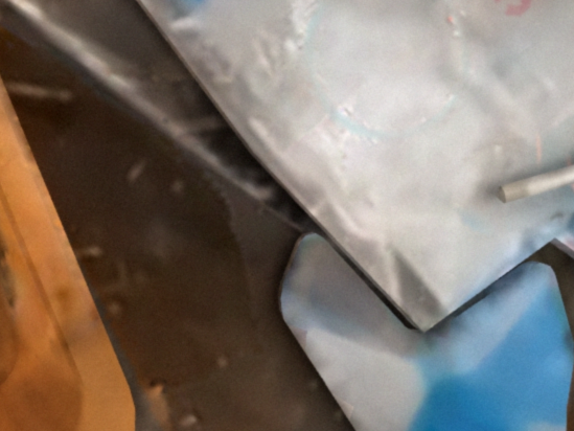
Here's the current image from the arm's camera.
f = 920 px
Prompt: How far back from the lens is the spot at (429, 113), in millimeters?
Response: 286 millimeters.

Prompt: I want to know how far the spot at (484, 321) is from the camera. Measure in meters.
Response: Roughly 0.29 meters from the viewpoint.

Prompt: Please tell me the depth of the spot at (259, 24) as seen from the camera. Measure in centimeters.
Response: Roughly 28 centimeters.

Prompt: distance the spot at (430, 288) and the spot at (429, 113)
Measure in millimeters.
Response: roughly 55 millimeters

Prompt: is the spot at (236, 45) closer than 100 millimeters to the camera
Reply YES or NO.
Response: NO

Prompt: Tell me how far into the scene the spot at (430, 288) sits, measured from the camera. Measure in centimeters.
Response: Around 29 centimeters.

